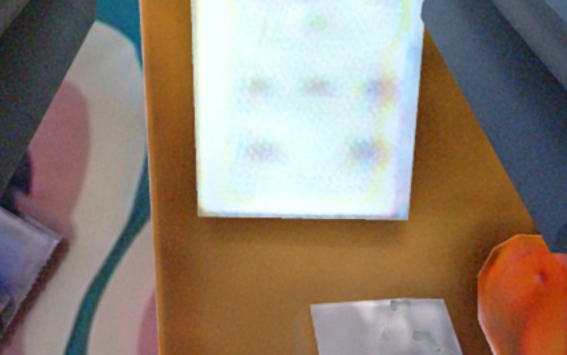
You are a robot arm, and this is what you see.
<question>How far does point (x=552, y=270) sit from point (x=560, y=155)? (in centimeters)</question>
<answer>8.1 centimeters</answer>
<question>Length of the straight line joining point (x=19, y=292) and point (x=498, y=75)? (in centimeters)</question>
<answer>34.3 centimeters</answer>
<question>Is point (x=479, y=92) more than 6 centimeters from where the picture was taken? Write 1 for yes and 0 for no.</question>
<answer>1</answer>
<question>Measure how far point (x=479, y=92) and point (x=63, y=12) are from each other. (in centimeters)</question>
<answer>5.9 centimeters</answer>
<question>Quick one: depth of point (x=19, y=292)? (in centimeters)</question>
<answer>37.5 centimeters</answer>
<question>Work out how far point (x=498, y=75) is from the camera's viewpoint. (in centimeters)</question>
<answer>8.6 centimeters</answer>
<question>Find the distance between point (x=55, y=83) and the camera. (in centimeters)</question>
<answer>9.1 centimeters</answer>
